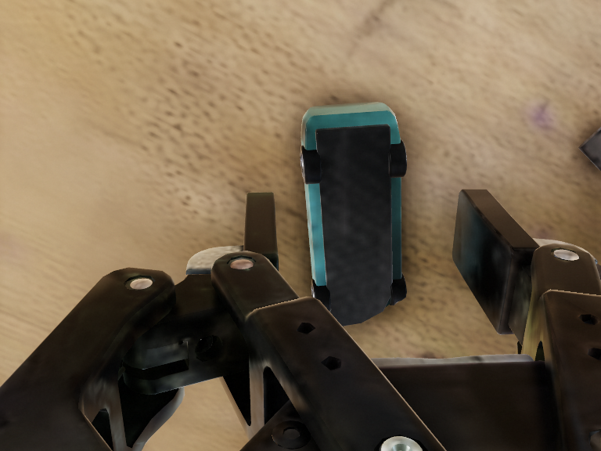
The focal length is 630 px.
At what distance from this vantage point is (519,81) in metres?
0.187

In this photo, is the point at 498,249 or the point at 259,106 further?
the point at 259,106

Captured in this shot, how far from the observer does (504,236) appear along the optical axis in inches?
5.41

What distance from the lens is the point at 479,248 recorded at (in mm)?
150

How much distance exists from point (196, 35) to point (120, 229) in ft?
0.201

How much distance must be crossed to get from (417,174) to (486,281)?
5.4cm

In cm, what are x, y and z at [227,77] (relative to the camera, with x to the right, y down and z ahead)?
(-2.1, -4.2, 18.0)

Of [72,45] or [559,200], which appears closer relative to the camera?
[72,45]

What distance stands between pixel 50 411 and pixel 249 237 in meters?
0.062

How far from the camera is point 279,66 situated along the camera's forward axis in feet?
0.591

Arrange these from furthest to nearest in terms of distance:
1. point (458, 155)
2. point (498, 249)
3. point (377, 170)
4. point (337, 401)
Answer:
point (458, 155), point (377, 170), point (498, 249), point (337, 401)

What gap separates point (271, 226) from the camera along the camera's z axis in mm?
142

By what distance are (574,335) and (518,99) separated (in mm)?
113

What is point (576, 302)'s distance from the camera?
3.93 inches

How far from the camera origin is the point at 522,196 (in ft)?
0.645

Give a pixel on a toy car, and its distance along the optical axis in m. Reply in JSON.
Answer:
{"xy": [339, 209], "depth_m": 0.174}

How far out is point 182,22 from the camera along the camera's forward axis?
6.89 inches

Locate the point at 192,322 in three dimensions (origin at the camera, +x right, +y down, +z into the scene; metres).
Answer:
(-0.020, 0.018, 0.114)
